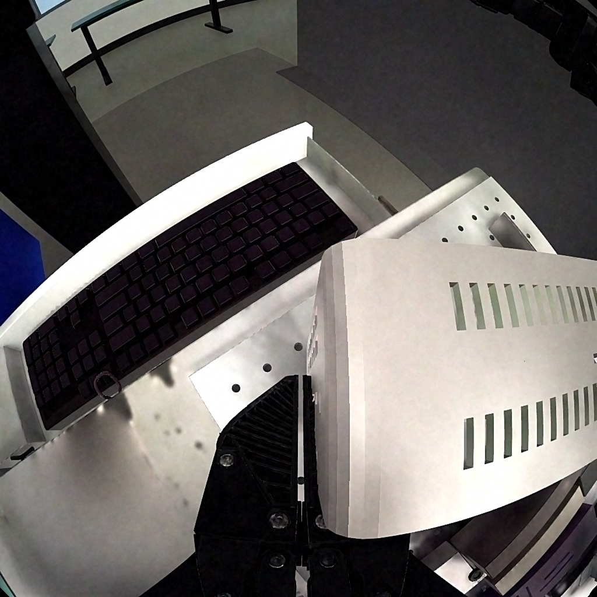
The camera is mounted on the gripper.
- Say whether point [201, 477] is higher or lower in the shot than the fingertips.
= Lower
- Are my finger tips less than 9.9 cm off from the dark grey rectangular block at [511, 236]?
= No
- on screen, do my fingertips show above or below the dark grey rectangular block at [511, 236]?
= Below
